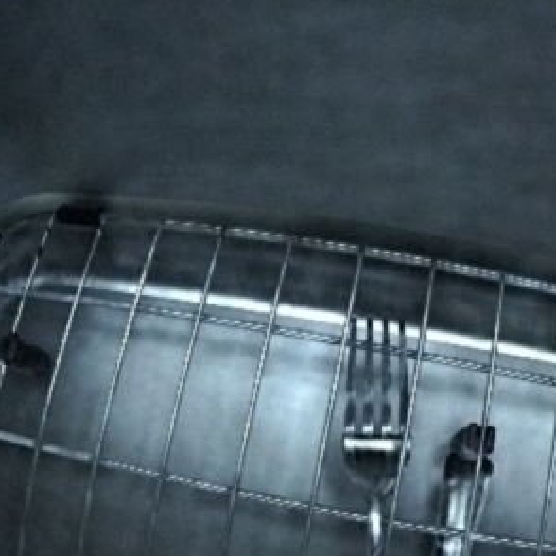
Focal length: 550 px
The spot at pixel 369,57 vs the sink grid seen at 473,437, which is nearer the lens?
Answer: spot at pixel 369,57
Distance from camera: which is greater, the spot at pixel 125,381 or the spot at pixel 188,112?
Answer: spot at pixel 125,381
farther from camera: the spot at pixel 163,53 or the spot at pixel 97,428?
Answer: spot at pixel 97,428
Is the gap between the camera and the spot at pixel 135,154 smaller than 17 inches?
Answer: yes
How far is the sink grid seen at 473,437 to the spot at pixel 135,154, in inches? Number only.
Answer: 6.1
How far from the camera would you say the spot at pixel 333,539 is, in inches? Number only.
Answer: 7.5
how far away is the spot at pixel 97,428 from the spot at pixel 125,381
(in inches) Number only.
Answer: 0.9
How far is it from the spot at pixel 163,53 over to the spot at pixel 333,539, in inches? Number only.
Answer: 6.9
